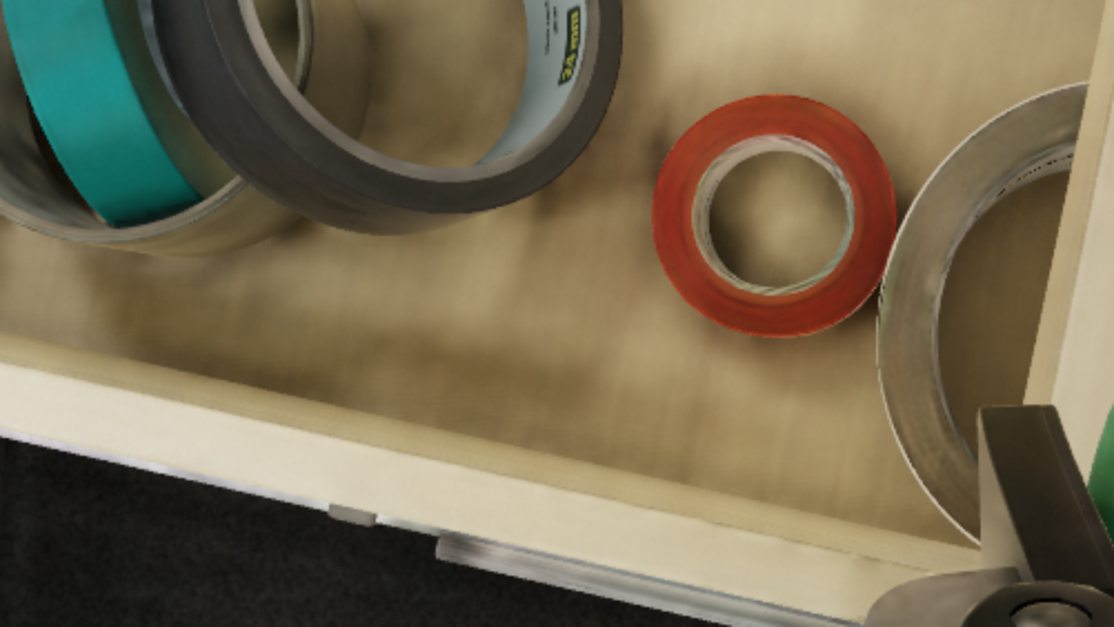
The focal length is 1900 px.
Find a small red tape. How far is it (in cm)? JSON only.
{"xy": [692, 256], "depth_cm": 41.0}
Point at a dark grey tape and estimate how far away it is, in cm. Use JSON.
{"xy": [207, 54], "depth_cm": 35.8}
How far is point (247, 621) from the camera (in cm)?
113.2
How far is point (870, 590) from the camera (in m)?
0.340
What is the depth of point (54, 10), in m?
0.363
